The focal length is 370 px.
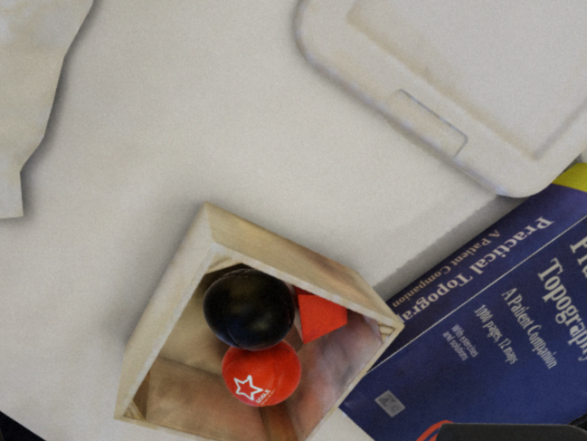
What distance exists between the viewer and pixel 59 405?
0.261m

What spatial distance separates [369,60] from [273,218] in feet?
0.360

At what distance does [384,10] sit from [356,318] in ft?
0.618

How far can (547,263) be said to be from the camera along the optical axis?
280 mm

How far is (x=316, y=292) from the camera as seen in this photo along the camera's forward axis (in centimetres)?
21.0

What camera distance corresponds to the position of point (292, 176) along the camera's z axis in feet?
0.813

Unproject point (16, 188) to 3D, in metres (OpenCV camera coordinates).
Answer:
(-0.161, -0.018, 0.185)

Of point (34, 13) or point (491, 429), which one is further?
point (34, 13)

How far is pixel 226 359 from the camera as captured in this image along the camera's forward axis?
254 mm

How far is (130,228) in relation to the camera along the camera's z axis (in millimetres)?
226

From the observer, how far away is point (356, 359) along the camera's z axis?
251mm

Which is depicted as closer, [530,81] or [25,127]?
[25,127]

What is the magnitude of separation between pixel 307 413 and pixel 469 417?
138 millimetres

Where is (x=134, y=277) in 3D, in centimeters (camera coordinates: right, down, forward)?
(-11.4, 4.0, 24.0)

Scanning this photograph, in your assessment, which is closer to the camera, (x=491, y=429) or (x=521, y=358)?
(x=491, y=429)

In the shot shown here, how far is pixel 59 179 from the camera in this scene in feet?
0.660

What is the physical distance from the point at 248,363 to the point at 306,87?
179 millimetres
